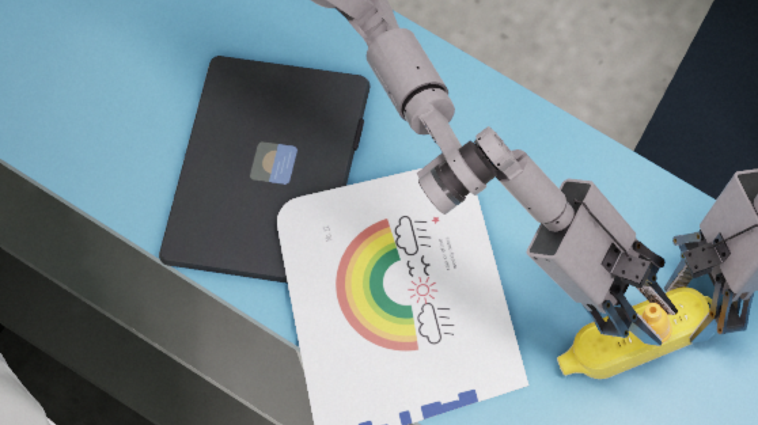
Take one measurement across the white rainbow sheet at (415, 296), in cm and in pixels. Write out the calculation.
Physical span ≈ 23.3 cm
Opposite edges: (296, 328), (498, 274)
Span in the image = sqrt((498 - 296)^2 + (328 - 274)^2) = 209 px
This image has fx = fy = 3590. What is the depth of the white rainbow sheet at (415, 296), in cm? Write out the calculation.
Depth = focal length * physical span / span in the image = 3590 * 23.3 / 209 = 400.2 cm
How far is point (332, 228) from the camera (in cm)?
402.5
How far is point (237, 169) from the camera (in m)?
4.08
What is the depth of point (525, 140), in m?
4.07
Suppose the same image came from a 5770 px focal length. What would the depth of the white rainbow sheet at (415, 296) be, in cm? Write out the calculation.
Depth = focal length * physical span / span in the image = 5770 * 23.3 / 209 = 643.3 cm
